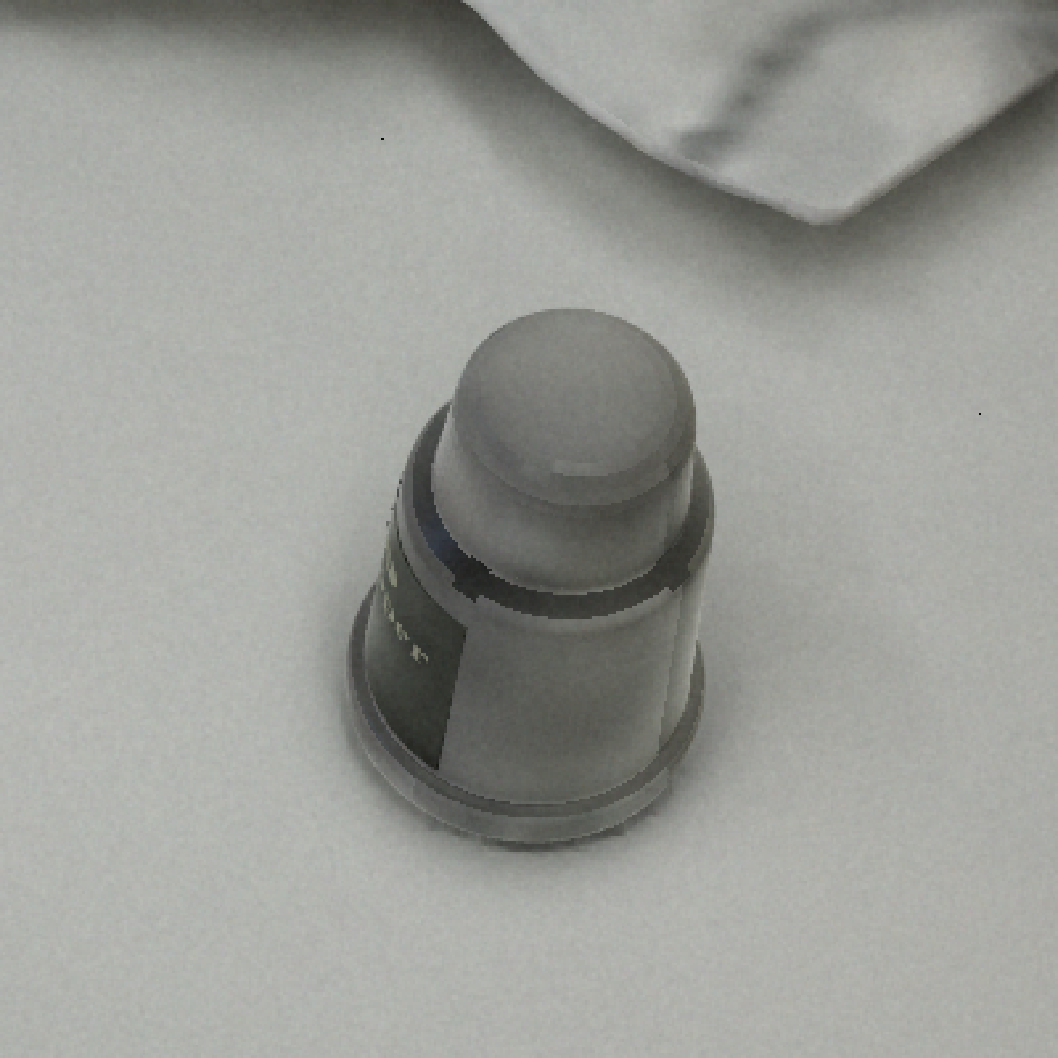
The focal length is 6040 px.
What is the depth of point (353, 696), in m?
0.759
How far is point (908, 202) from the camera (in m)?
0.817
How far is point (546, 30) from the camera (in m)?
0.796
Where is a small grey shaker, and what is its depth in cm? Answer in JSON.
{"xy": [514, 675], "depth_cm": 72.9}
